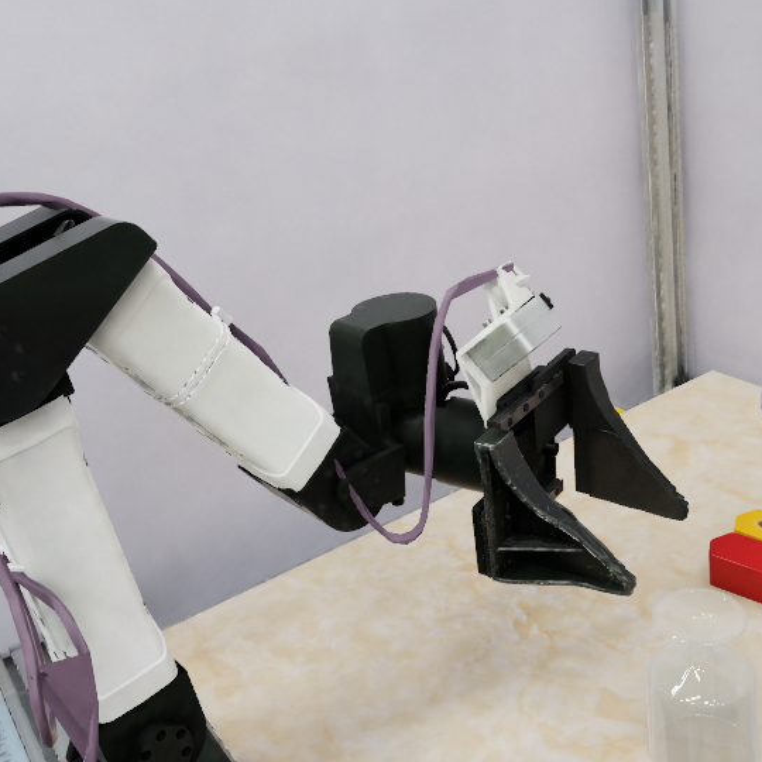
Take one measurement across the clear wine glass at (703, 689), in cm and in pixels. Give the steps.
Real size ≈ 6.6 cm
Edges: (646, 689), (757, 689)
Apparent size = 757 - 646 = 111 px
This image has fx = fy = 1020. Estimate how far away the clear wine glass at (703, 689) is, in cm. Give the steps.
Distance = focal length * real size / apparent size = 1020 * 6.6 / 111 = 60.6 cm
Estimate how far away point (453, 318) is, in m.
1.057
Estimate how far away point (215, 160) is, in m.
0.882
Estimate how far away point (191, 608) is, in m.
0.997
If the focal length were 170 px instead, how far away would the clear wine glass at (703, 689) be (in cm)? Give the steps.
Distance = focal length * real size / apparent size = 170 * 6.6 / 111 = 10.1 cm
